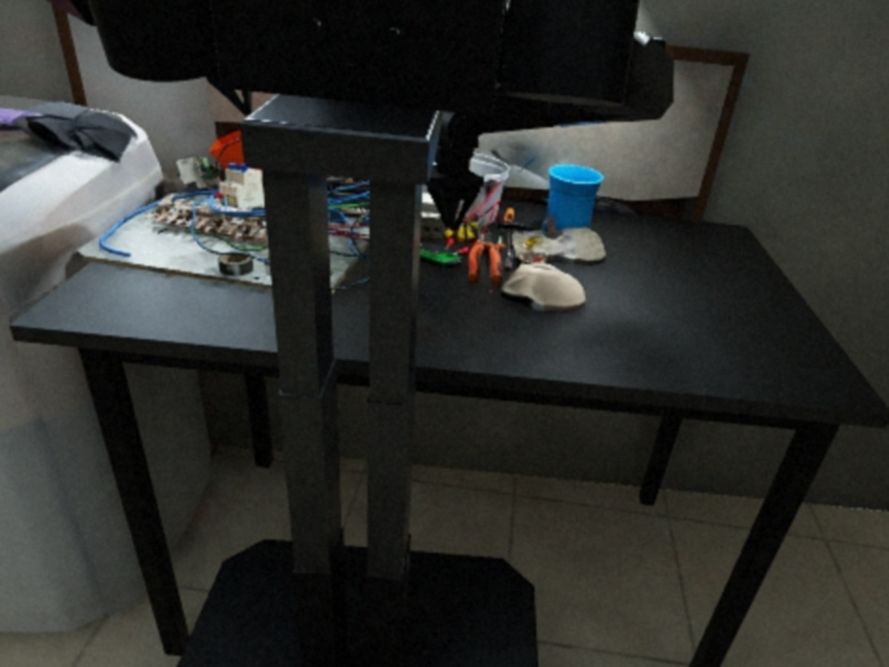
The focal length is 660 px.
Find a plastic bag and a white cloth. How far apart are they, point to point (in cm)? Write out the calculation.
Plastic bag: at (576, 250), depth ≈ 121.9 cm
White cloth: at (542, 280), depth ≈ 107.6 cm
Difference in the image plane ≈ 10.3 cm
Depth difference = 121.9 − 107.6 = 14.3 cm
Distance = √(difference in the image plane² + depth difference²) = √(10.3² + 14.3²) = 17.6 cm
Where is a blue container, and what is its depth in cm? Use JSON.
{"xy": [576, 199], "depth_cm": 123.5}
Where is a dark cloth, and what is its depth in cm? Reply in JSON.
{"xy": [77, 132], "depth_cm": 111.7}
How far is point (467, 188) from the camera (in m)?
1.114
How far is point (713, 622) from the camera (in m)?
1.264
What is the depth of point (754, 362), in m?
0.981
